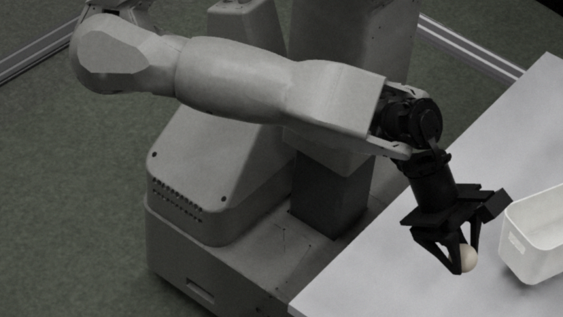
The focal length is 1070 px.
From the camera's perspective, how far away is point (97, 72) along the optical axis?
1.457m

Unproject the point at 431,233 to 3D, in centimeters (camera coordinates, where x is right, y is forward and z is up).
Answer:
(19.8, 140.6, -9.9)

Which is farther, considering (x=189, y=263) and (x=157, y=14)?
(x=157, y=14)

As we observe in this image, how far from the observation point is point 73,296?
91.20 inches

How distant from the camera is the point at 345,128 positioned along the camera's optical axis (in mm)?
1363

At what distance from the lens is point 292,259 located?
2.104 meters

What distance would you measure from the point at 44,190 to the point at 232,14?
790 millimetres

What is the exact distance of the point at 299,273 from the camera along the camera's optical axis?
2080 millimetres

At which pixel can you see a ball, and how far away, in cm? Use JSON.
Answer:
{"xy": [469, 260], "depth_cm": 143.5}

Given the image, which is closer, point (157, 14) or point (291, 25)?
point (291, 25)

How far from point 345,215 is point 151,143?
720 millimetres

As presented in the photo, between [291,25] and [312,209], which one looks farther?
[312,209]

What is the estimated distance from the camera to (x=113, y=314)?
7.514 feet

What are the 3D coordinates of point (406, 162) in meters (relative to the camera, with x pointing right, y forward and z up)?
(0.167, 1.420, -0.006)

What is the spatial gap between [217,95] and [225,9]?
627 mm

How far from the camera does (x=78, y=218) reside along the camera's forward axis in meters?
2.478

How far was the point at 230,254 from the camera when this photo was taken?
2.103m

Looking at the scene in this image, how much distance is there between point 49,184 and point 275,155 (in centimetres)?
69.3
